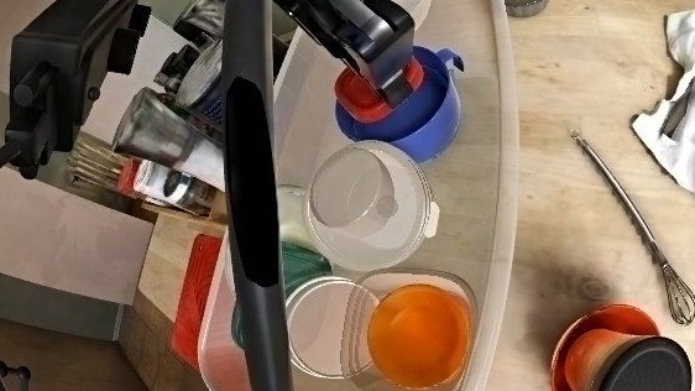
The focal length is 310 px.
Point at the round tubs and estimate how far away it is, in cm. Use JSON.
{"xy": [365, 220], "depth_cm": 19.7}
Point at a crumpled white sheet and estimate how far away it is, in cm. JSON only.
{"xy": [670, 157], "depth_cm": 12.6}
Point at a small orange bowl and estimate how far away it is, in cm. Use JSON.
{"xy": [405, 349], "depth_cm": 21.3}
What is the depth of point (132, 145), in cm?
22.5
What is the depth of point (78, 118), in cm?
6.5
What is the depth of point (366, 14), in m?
0.104
